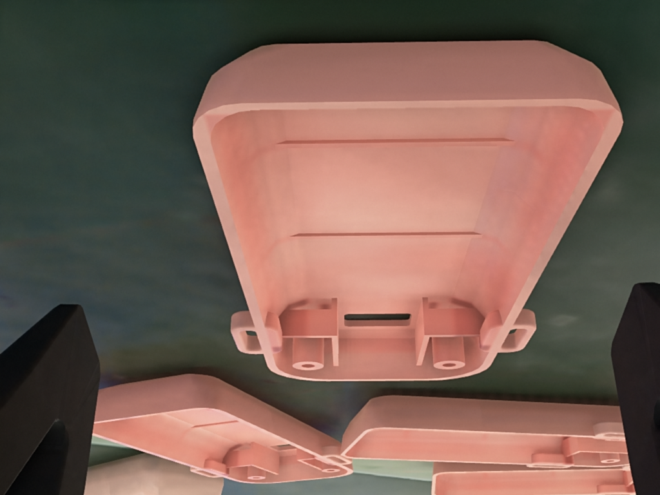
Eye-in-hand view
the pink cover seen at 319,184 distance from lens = 0.103 meters
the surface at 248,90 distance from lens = 0.072 meters
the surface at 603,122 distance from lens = 0.074 meters
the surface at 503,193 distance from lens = 0.103 meters
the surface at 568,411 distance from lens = 0.205 meters
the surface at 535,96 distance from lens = 0.071 meters
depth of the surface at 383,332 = 0.154 meters
